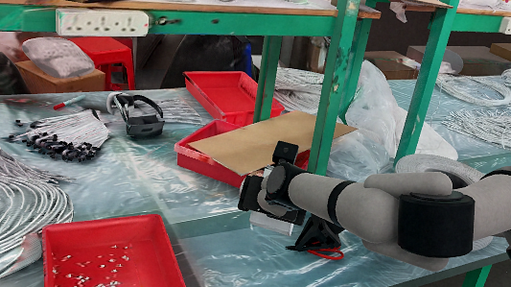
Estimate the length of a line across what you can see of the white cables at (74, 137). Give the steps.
Physical size ≈ 21.4 cm
Edge pixels: (32, 146), (108, 130)
Apparent size = sqrt((108 - 32)^2 + (146 - 130)^2) = 78 px
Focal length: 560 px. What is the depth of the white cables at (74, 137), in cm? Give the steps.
Depth = focal length * physical size / apparent size = 560 * 21.4 / 78 = 153.6 cm
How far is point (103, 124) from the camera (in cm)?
173.0
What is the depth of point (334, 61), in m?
1.451
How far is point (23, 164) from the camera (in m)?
1.474
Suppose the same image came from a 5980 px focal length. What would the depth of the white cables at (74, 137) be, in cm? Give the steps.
Depth = focal length * physical size / apparent size = 5980 * 21.4 / 78 = 1640.7 cm
